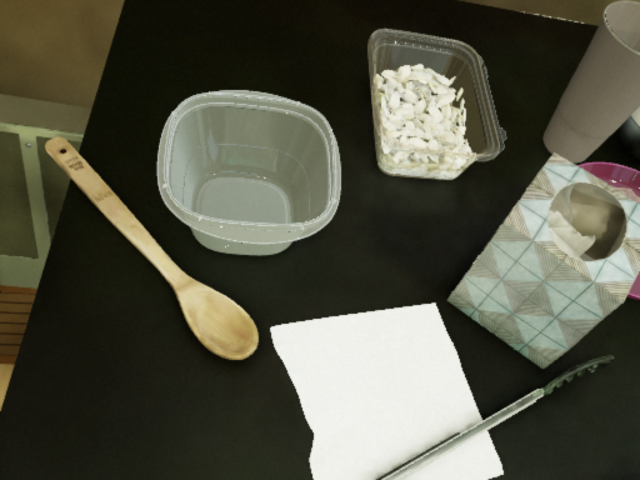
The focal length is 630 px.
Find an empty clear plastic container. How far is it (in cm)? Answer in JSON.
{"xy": [228, 165], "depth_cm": 65.2}
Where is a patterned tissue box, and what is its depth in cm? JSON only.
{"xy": [506, 299], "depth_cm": 56.6}
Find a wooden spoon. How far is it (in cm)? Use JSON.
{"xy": [218, 310], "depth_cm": 56.2}
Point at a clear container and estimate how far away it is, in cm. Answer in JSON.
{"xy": [413, 50], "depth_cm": 75.2}
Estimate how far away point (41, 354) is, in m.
0.518
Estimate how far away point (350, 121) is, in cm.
73.9
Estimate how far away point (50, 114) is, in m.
1.089
